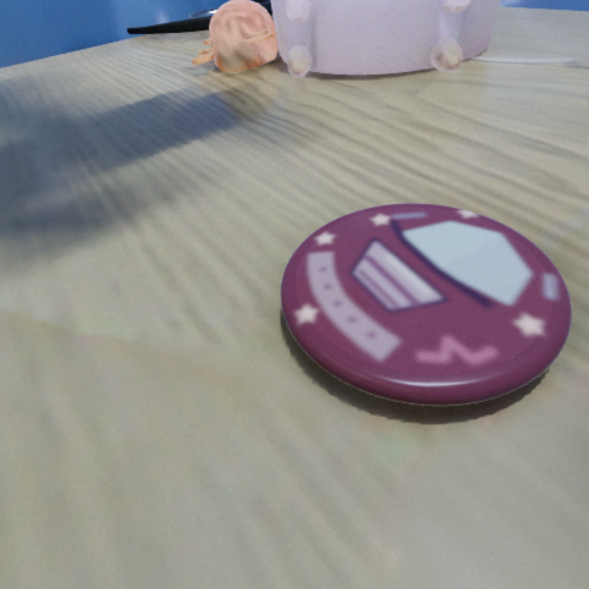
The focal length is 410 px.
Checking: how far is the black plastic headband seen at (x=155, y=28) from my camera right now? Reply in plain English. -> From the lens, the black plastic headband seen at (x=155, y=28) is about 31.4 centimetres away.
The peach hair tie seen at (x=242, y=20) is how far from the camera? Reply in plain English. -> The peach hair tie seen at (x=242, y=20) lies at roughly 20.3 centimetres from the camera.
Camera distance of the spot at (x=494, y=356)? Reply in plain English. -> The distance between the lens and the spot at (x=494, y=356) is 6.3 centimetres.
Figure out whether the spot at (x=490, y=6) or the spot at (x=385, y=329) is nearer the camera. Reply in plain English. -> From the camera's viewpoint, the closer of the spot at (x=385, y=329) and the spot at (x=490, y=6) is the spot at (x=385, y=329).
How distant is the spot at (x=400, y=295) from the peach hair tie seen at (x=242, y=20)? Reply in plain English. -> Measured point to point, the peach hair tie seen at (x=242, y=20) and the spot at (x=400, y=295) are 19.8 centimetres apart.
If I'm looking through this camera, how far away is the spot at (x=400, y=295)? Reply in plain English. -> The spot at (x=400, y=295) appears at a camera distance of 7.3 centimetres.
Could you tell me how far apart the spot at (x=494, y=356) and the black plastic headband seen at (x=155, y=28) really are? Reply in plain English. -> From the spot at (x=494, y=356) to the black plastic headband seen at (x=155, y=28) it is 36.3 centimetres.
